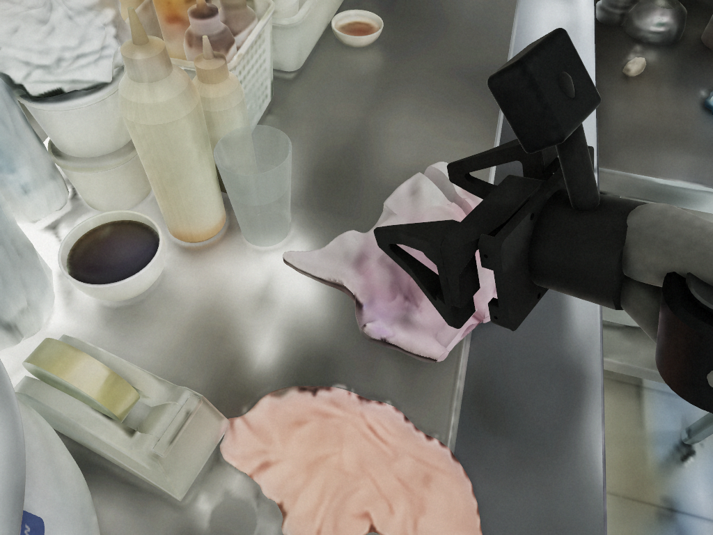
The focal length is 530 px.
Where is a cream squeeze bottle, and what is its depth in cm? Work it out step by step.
Position in the image: (169, 160)
Opposite edges: (137, 152), (205, 124)
Size in pixels = sqrt((205 - 137)**2 + (152 - 124)**2) = 74 px
Physical size ~ 7.5 cm
Distance from the camera = focal length * physical size / size in pixels = 530 * 7.5 / 74 = 53.7 cm
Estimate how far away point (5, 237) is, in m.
0.49
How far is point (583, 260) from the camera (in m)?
0.26
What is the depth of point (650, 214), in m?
0.25
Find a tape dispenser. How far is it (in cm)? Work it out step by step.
Position in the image: (102, 400)
Opposite edges: (29, 355), (208, 458)
Size in pixels = sqrt((208 - 29)**2 + (458 - 355)**2) = 207 px
Physical size ~ 17.5 cm
Distance from the camera = focal length * physical size / size in pixels = 530 * 17.5 / 207 = 44.8 cm
